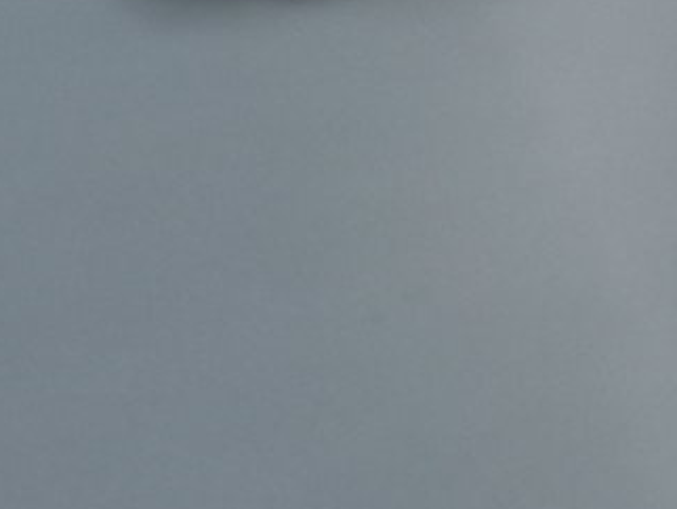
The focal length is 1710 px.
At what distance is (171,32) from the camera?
0.430 m

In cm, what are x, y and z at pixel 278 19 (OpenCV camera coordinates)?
(-1.5, -6.0, 43.5)

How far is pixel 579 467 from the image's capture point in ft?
0.990

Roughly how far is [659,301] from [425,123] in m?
0.081

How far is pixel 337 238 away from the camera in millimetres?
358

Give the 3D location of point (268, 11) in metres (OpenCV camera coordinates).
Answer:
(-0.018, -0.062, 0.438)

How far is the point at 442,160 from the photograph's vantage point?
38.2 cm

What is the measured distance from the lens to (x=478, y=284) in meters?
0.345

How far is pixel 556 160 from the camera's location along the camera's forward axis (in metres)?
0.381

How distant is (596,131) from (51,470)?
0.506 ft

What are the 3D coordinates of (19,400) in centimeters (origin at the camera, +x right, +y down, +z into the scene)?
(-5.8, 2.7, 31.9)

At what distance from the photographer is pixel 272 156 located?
0.384m

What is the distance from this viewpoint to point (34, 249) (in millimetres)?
357

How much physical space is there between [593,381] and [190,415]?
75 mm

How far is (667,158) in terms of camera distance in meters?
0.381
